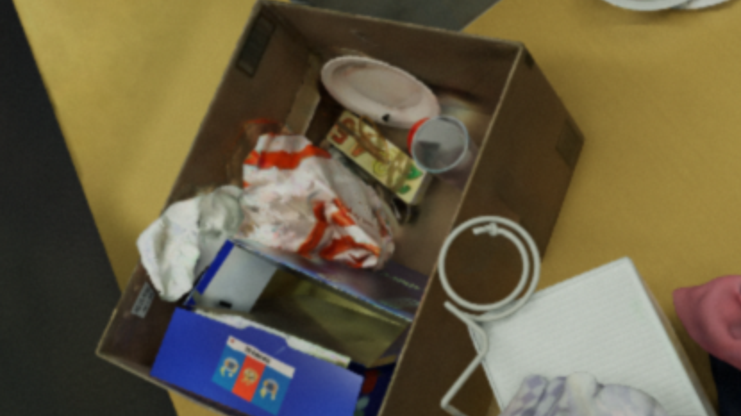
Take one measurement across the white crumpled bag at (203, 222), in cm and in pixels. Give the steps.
True size ≈ 15.6 cm
Endpoints: (149, 276), (239, 187)
Size in the image = √((239 - 149)² + (276 - 187)²) = 127 px
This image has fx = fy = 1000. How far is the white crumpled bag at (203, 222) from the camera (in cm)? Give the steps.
Depth = focal length × true size / size in the image = 1000 × 15.6 / 127 = 122.8 cm
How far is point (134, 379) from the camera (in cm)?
231.6
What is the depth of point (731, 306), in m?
1.00
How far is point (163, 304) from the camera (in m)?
1.20
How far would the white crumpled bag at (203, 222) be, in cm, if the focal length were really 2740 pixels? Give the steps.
Depth = focal length × true size / size in the image = 2740 × 15.6 / 127 = 336.6 cm
